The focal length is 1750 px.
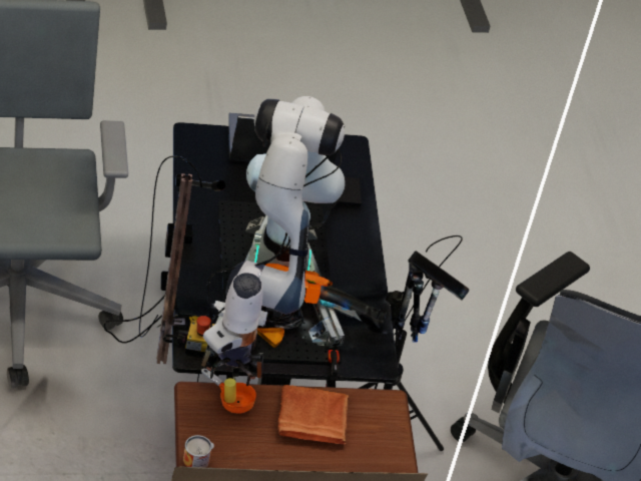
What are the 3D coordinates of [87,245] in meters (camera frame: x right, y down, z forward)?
(-0.684, 0.013, 5.154)

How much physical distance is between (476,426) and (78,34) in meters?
1.687

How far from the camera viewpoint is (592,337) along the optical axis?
4.473 metres

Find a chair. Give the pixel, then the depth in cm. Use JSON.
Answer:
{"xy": [61, 197], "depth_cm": 528.0}

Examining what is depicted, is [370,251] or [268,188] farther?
[370,251]

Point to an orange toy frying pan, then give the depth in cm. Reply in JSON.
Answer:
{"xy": [247, 397], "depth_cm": 445.2}

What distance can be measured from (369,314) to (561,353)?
0.535 metres

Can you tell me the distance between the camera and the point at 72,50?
522.3 cm

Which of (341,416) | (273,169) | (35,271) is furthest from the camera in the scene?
(35,271)

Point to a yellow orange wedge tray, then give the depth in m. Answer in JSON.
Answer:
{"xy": [271, 334], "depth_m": 4.675}

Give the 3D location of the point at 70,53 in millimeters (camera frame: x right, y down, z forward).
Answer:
(-745, -557, 5230)

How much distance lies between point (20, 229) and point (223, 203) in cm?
62.4

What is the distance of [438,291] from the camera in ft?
15.080

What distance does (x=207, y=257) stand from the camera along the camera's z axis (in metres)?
4.876

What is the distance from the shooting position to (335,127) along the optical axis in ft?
13.840

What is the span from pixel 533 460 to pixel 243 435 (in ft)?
3.999

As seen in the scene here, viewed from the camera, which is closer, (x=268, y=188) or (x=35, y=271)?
(x=268, y=188)

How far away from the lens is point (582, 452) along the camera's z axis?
4.771m

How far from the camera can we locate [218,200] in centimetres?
505.0

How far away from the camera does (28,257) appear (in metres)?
5.129

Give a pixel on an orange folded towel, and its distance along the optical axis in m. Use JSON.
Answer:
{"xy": [324, 416], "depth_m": 4.428}
